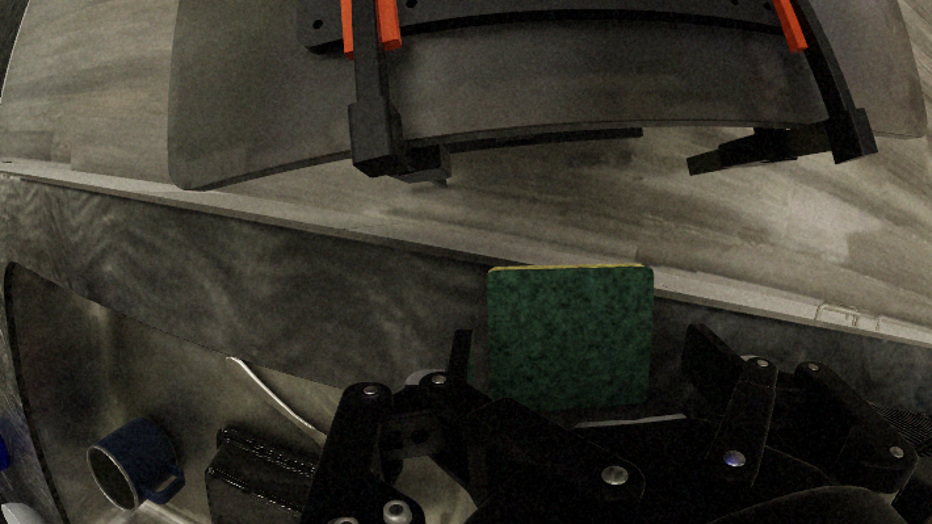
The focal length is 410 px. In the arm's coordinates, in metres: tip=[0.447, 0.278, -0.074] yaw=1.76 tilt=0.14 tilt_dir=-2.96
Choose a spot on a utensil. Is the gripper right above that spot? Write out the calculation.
Utensil: at (235, 368)
Going straight down, the gripper lands at: (572, 326)
Offset right in the picture ≈ -0.296 m
Offset up in the picture ≈ -0.093 m
Picture right, in the arm's axes = (cos(yaw), sin(yaw)) = (cos(1.76), sin(1.76)) = (-0.188, 0.982)
Picture up, in the arm's axes = (-sin(yaw), cos(yaw)) = (-0.982, -0.188)
Move = offset right × picture right + offset up × picture up = -0.296 × (-0.188, 0.982) + (-0.093) × (-0.982, -0.188) = (0.147, -0.273) m
New position = tip + move = (0.447, 0.278) + (0.147, -0.273) = (0.594, 0.005) m
Distance to move = √(0.147² + (-0.273)²) = 0.310 m
Lined up (within 0.02 m)? 0.310 ≥ 0.02, so no
